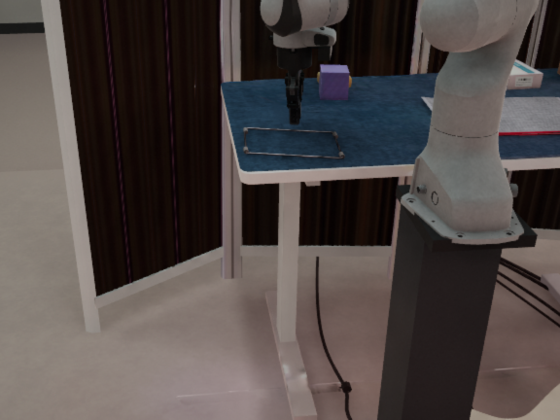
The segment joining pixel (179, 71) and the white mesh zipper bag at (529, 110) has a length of 0.9 m.
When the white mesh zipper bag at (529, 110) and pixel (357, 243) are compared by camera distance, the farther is pixel (357, 243).
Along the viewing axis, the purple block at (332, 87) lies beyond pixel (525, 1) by 0.7 m.
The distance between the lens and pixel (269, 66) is 2.0 m.
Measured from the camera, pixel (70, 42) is 1.7 m away.
